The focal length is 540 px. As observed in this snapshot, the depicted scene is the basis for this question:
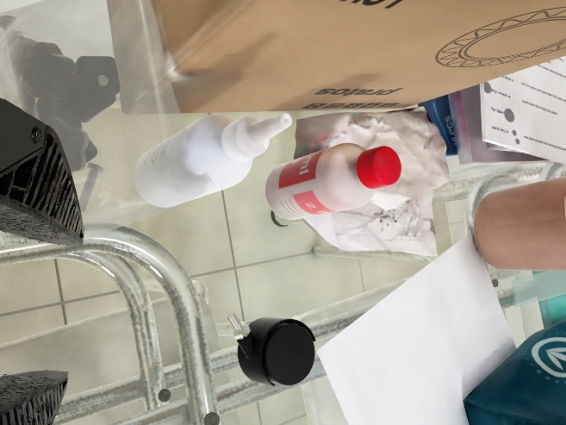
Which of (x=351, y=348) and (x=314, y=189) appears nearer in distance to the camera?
(x=314, y=189)

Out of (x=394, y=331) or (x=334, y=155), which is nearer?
(x=334, y=155)

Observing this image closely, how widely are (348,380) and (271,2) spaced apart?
29.5cm

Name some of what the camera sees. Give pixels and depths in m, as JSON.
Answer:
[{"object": "small bottle", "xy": [316, 190], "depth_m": 0.341}, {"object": "black caster wheel", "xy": [261, 358], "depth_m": 0.337}, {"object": "white paper sheet", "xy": [431, 322], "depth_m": 0.470}]

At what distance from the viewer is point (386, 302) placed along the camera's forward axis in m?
0.44

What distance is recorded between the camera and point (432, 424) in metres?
0.46

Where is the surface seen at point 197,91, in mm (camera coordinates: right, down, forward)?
(-49, -70, 315)

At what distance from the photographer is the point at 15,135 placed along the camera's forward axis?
13.6cm

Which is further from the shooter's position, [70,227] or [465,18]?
[465,18]

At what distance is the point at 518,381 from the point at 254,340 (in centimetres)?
26.3

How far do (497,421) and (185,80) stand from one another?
1.219ft

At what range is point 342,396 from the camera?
0.41 meters

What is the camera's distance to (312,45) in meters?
0.27

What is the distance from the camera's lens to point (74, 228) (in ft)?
0.58

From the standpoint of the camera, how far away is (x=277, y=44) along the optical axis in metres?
0.26

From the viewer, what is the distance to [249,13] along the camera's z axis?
0.721 feet

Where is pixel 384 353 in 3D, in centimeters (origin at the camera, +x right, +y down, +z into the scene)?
(8.2, 11.4, 43.6)

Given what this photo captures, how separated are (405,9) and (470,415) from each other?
1.225 ft
